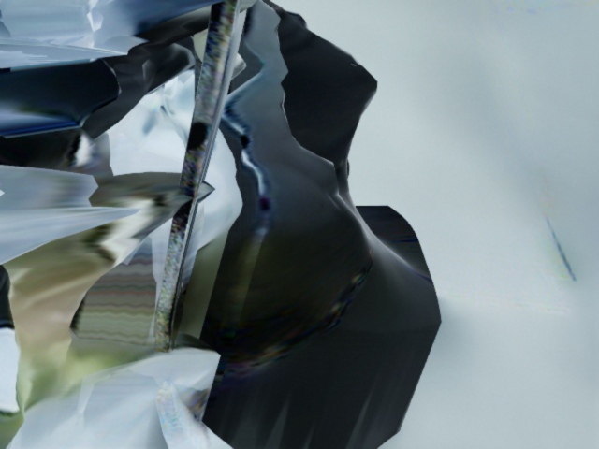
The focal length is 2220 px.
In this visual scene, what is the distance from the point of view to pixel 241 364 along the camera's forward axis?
219.7 cm

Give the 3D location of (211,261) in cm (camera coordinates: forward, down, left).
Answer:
(215.2, 3.6, 8.6)

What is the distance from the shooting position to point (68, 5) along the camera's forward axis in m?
1.32

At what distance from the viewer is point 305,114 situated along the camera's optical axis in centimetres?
221.0

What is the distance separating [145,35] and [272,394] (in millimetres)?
457

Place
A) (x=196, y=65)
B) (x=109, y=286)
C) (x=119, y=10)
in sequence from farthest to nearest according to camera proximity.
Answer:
(x=109, y=286)
(x=196, y=65)
(x=119, y=10)

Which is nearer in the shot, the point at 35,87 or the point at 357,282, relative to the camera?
the point at 35,87

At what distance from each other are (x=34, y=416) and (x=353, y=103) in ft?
1.44

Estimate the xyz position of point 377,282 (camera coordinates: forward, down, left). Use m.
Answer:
(2.142, 0.056, -0.075)

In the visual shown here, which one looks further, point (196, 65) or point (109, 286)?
point (109, 286)

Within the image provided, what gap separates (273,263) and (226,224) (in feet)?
0.19

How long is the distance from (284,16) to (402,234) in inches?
12.65

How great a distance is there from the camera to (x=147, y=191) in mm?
2031

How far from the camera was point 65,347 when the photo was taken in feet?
7.04

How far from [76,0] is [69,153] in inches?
28.96

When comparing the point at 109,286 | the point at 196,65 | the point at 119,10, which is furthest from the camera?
the point at 109,286

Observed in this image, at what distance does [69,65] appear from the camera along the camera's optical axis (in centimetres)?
136.1

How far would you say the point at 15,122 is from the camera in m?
1.39

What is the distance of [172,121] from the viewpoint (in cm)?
208.5

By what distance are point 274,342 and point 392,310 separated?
4.68 inches

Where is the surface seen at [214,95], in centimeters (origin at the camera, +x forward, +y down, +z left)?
(191.4, -11.1, 7.3)

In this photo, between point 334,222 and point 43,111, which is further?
point 334,222

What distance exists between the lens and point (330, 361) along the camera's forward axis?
216.1 centimetres
